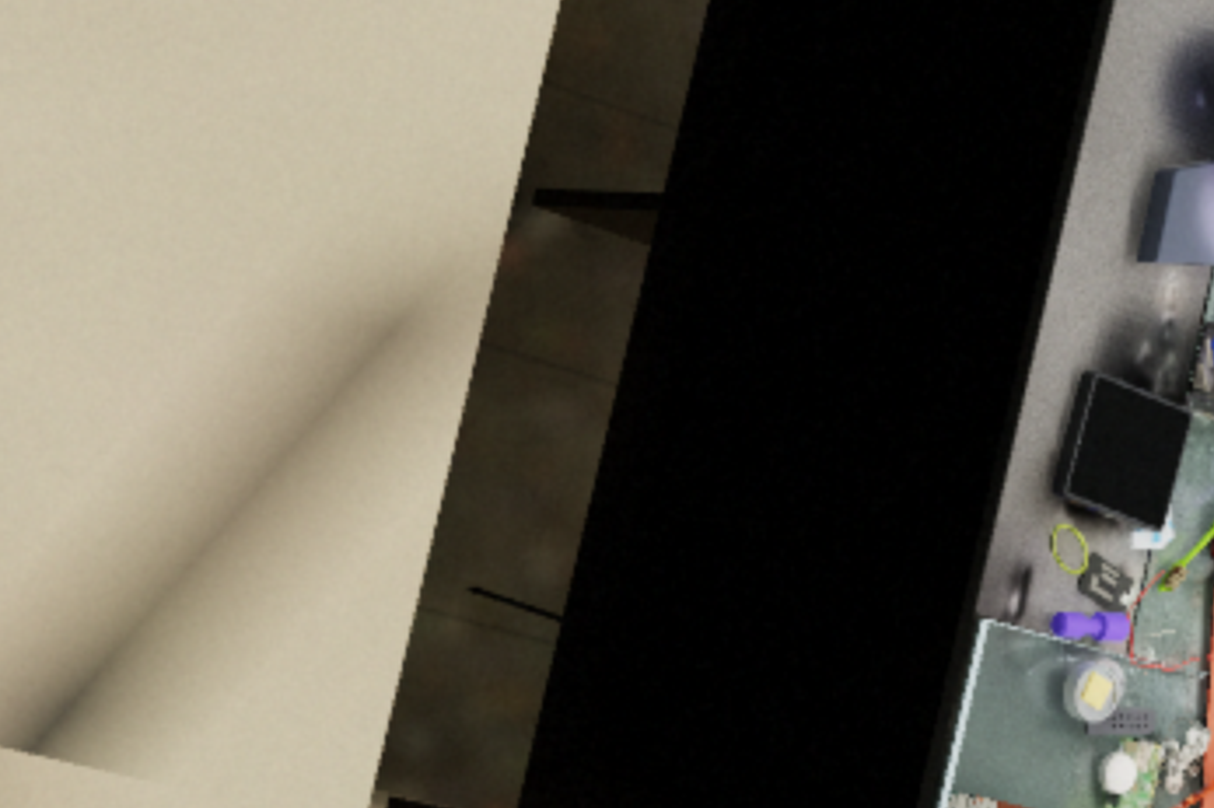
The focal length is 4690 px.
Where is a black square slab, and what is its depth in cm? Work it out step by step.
Location: (1121, 428)
Edge pixels: (1105, 513), (1139, 388)
Span in the image = √((1139 - 1105)² + (513 - 388)²) = 130 px
Physical span ≈ 11.3 cm
Depth = focal length × physical span / span in the image = 4690 × 11.3 / 130 = 407.7 cm
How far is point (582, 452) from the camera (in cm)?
470.4
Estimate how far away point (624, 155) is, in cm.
471.7
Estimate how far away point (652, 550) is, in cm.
434.7
